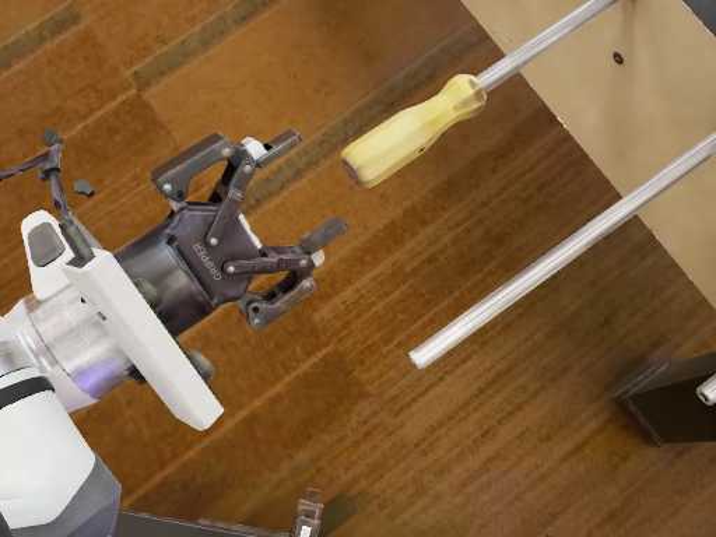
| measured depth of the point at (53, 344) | 0.52 m. |
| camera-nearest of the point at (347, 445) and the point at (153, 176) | The point at (153, 176). |
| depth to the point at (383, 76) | 1.55 m. |
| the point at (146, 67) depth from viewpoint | 1.55 m. |
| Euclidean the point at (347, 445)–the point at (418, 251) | 0.37 m. |
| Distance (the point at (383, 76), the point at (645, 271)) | 0.61 m. |
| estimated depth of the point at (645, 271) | 1.48 m. |
